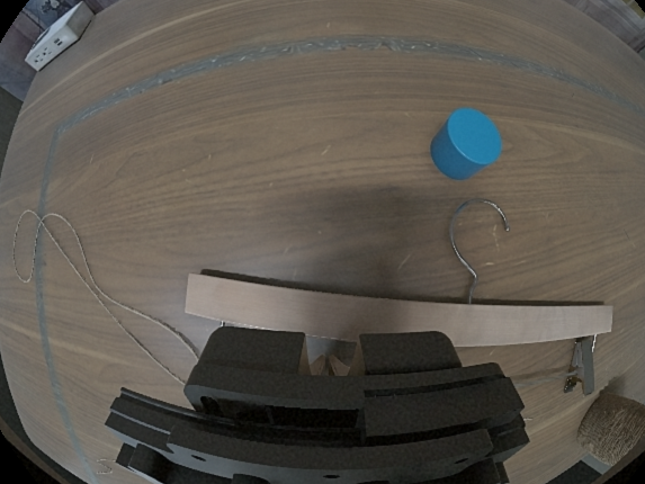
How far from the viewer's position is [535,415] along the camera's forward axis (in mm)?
142

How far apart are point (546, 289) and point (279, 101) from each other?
0.25 m

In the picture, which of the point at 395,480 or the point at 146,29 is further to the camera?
the point at 146,29

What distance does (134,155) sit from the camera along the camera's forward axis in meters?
0.17

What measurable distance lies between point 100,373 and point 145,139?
210mm

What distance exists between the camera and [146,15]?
19.8cm

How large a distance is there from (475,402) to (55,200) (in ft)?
1.14

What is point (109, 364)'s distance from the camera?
0.521 ft

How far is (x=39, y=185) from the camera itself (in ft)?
0.59

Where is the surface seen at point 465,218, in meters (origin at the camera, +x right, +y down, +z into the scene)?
(0.097, -0.015, 0.161)

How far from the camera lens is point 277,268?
162 mm

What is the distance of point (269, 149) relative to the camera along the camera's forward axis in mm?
170

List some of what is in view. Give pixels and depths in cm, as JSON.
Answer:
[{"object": "blue cylinder", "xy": [476, 142], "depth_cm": 13.3}]

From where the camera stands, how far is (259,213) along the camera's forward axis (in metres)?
0.17

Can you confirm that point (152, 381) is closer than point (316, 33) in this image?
Yes

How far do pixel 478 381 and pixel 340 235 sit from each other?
13.0 cm

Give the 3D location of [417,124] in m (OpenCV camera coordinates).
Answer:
(0.068, -0.085, 0.169)

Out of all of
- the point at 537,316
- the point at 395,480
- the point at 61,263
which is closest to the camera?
the point at 395,480
